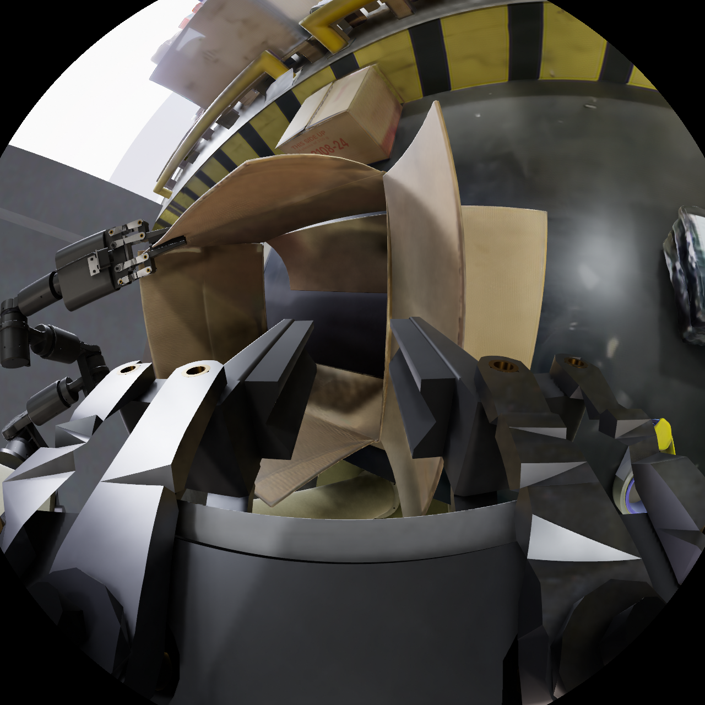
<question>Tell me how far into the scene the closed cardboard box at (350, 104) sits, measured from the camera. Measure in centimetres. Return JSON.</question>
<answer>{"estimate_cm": 51.0}</answer>
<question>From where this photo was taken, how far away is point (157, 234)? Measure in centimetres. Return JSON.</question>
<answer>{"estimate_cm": 29.5}</answer>
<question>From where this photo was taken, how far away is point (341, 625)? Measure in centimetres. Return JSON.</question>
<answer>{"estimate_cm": 1.3}</answer>
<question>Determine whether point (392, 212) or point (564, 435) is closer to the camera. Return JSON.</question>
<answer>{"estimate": "point (564, 435)"}</answer>
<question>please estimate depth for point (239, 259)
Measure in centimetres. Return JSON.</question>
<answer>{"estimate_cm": 57.7}</answer>
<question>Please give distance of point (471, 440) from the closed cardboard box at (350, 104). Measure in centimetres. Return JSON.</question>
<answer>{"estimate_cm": 79.7}</answer>
